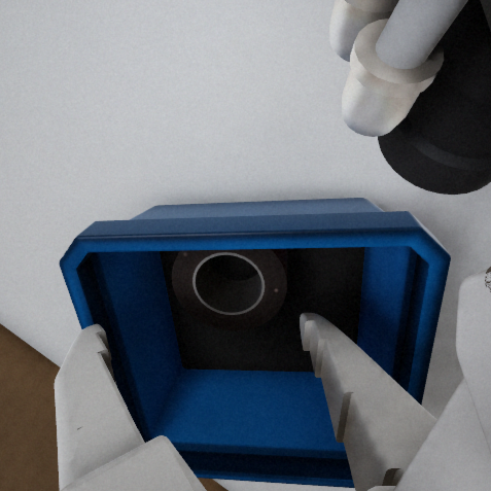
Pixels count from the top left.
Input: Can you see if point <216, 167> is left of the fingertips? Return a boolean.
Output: true
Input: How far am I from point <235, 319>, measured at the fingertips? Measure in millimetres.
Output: Estimated at 29 millimetres.
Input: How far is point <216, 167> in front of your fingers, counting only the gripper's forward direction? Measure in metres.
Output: Something like 0.052 metres.
